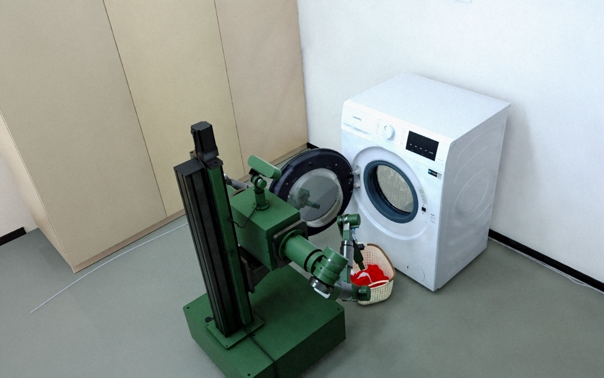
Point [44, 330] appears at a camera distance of two hundred fifty-four centimetres.
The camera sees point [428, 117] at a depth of two hundred twenty-three centimetres.
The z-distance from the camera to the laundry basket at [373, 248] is two hundred sixty-four centimetres.
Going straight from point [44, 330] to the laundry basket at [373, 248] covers one hundred sixty-nine centimetres.
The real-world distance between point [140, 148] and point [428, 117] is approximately one hundred fifty-six centimetres.
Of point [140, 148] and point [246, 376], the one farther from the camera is point [140, 148].
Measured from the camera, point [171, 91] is two hundred eighty-three centimetres away.
